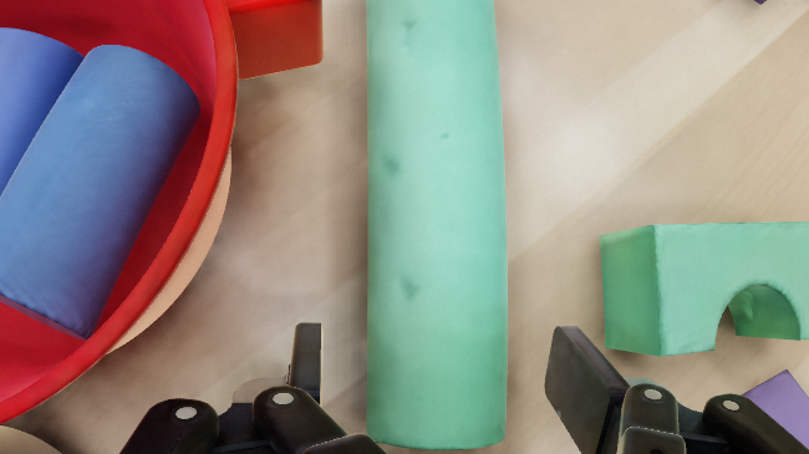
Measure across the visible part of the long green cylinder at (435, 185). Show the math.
Real size ≈ 3.8 cm
Edge pixels: (368, 185), (505, 185)
Size in the image = 505 - 368 = 137 px
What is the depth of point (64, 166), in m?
0.141
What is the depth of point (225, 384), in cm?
18.9
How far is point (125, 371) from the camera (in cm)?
18.9
